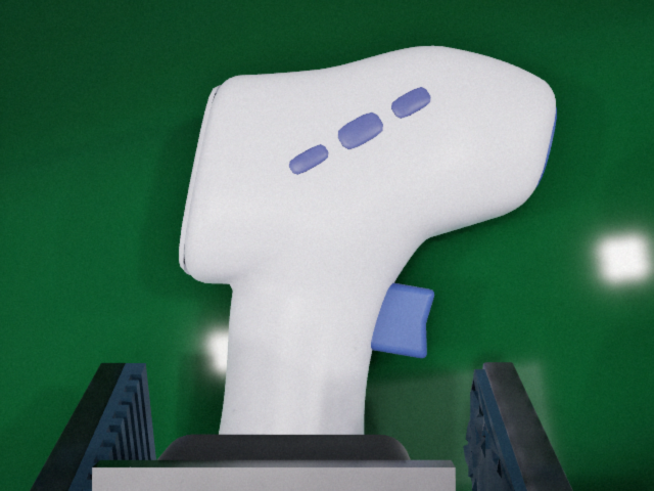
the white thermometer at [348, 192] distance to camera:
6.9in.
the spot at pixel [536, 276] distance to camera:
8.3in.
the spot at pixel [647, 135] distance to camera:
8.5in.
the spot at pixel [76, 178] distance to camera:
8.4in.
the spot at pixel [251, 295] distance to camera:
7.1in.
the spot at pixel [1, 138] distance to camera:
8.4in.
